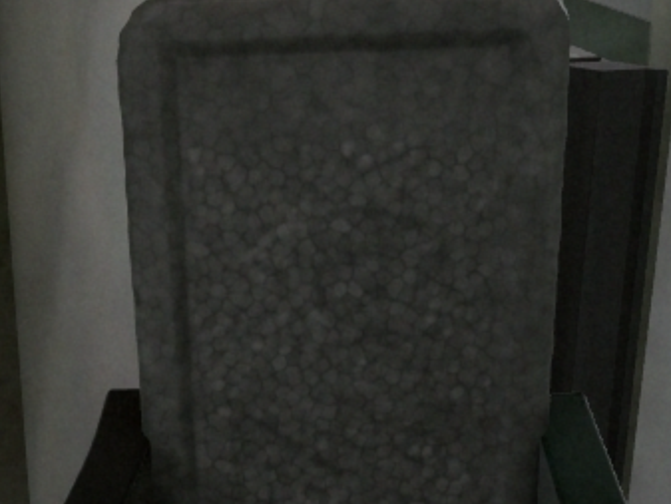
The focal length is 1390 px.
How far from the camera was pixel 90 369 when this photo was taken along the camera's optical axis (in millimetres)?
807

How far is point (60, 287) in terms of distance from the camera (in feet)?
2.912

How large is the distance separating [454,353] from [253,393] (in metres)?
0.024

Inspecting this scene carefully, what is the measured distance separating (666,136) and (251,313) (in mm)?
95

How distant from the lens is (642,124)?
8.68 inches

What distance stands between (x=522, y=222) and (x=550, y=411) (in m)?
0.029

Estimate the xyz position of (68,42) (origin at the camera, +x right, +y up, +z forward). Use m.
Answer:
(-0.143, 0.112, 0.757)

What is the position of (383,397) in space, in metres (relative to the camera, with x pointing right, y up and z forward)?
(0.006, -0.017, 0.164)

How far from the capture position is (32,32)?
2.896 ft

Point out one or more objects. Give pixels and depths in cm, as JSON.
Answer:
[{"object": "gray eraser block", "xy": [387, 299], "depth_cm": 16.0}]

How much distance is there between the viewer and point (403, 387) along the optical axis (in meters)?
0.164

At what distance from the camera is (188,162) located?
154mm

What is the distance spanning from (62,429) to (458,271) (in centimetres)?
82.8

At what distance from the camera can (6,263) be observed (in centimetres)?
113.8

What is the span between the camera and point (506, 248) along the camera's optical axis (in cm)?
15.7
